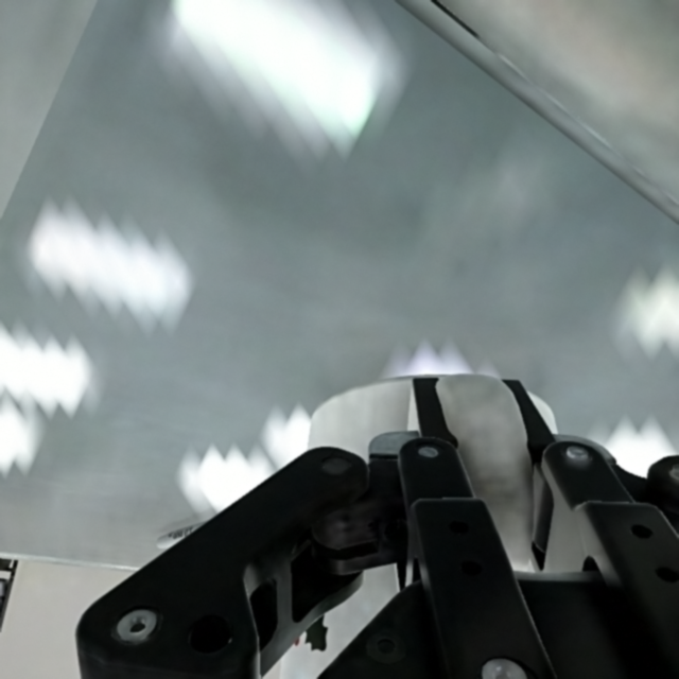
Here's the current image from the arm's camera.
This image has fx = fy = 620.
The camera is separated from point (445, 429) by 5.4 in.
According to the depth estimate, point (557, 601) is 3.5 in from the camera.
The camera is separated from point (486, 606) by 3.1 in.
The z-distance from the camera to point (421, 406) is 5.8 in.
